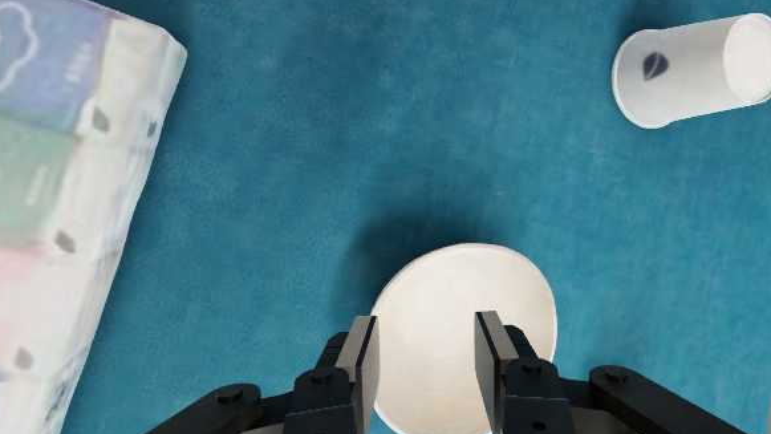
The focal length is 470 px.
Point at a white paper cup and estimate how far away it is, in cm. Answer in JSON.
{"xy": [705, 60], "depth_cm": 27.8}
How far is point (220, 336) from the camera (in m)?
0.272
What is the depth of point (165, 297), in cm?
26.1
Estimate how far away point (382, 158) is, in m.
0.295
